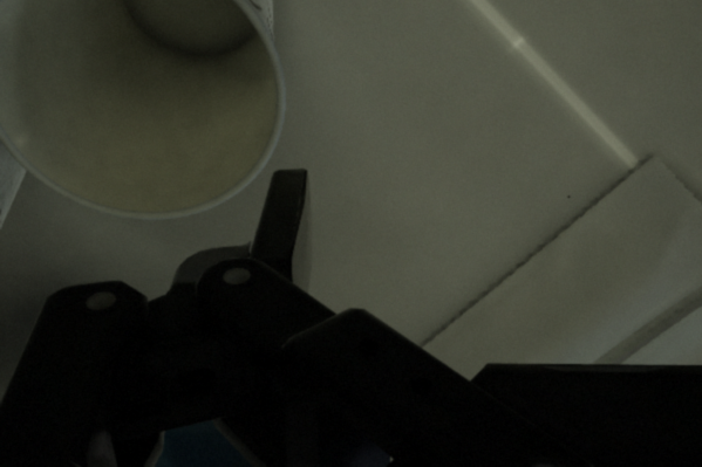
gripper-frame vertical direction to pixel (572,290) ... down
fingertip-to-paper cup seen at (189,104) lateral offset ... 10.1 centimetres left
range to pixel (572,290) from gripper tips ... 25.0 centimetres
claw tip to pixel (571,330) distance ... 26.7 centimetres
